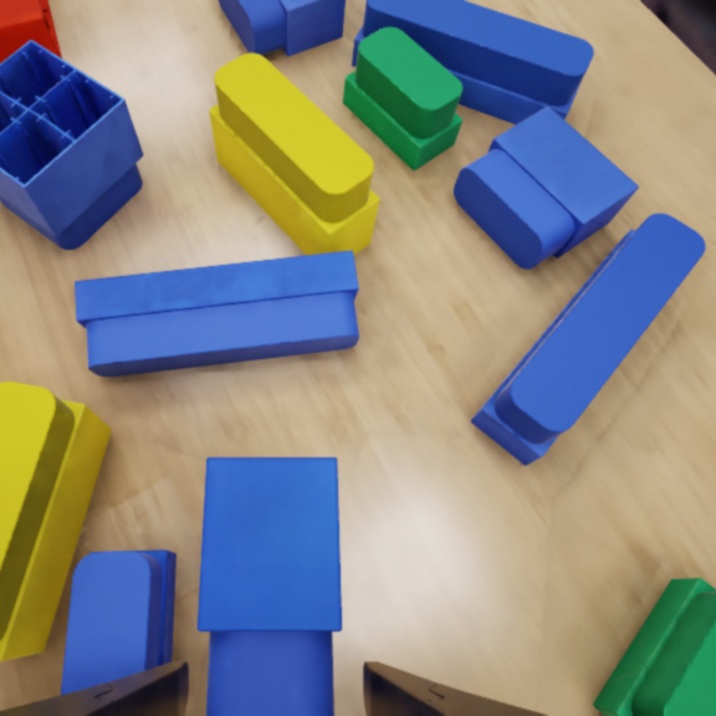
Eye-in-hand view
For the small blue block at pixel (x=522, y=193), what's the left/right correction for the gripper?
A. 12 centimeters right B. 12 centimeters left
A.
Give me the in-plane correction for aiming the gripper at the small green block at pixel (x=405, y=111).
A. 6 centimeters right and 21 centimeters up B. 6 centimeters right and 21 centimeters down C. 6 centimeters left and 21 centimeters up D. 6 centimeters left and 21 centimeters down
A.
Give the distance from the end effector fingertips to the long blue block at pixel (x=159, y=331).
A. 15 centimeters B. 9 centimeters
A.
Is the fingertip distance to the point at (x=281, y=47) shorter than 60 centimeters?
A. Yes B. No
A.
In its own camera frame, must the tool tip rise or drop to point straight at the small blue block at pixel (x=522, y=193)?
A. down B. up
B.
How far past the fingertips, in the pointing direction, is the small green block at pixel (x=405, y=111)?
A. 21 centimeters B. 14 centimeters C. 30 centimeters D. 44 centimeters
B.
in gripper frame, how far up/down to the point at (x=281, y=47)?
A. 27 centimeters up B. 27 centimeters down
A.
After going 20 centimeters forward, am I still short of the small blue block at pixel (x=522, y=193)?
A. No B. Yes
A.
